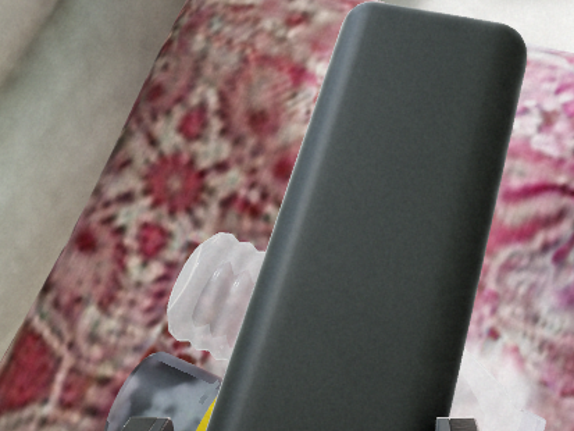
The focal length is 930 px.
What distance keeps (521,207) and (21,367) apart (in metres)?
0.282

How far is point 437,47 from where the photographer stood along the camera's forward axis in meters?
0.186

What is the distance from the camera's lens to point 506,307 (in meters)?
0.482

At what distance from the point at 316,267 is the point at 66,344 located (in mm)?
377

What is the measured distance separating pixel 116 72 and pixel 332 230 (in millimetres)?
464

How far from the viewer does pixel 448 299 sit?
16.2 centimetres

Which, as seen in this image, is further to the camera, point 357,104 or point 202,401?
point 202,401

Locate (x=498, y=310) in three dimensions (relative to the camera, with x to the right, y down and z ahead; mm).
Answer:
(111, 50, 484)

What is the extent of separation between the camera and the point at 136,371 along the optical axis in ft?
1.526

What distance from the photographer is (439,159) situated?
0.174 meters

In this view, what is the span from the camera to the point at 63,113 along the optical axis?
1.908 feet

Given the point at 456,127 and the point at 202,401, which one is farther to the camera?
the point at 202,401

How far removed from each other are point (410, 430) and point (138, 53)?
504 millimetres

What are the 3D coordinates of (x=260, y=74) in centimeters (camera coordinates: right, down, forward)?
(-1.5, -8.1, 53.6)

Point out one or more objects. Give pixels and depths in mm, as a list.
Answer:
- black rectangular block (334, 348): 160 mm

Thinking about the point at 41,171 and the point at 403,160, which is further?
the point at 41,171

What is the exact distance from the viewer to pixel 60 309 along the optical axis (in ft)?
1.731

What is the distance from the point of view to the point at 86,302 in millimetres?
523
